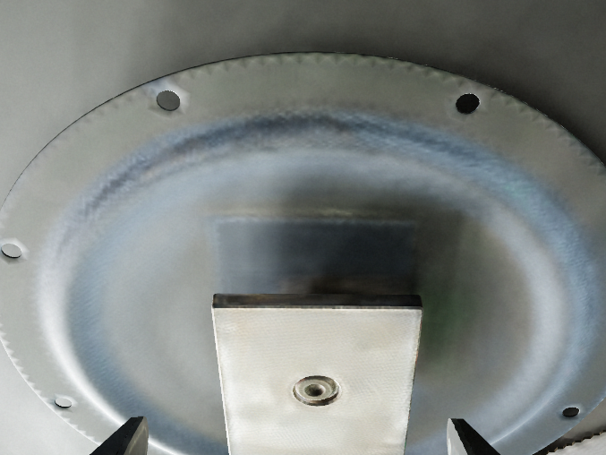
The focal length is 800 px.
Prompt: What depth does the camera see the spot at (x=468, y=353) at?
Response: 17.8 centimeters

Prompt: I need to know if the round grey metal disc near (x=334, y=334) is closer than 7.1 centimeters to the camera.
Response: nope

Prompt: quick q: the spot at (x=268, y=232) farther from cam than the spot at (x=167, y=382)?
Response: nope

Prompt: Compare the depth of the spot at (x=489, y=322) and the spot at (x=251, y=193). Which is farther?
Response: the spot at (x=489, y=322)

Prompt: how far away is the spot at (x=251, y=193) from the round grey metal disc near (x=334, y=334)
Response: 3.1 centimeters

Prompt: Next, the distance between the spot at (x=20, y=60) and the spot at (x=268, y=232).
Response: 6.8 centimeters

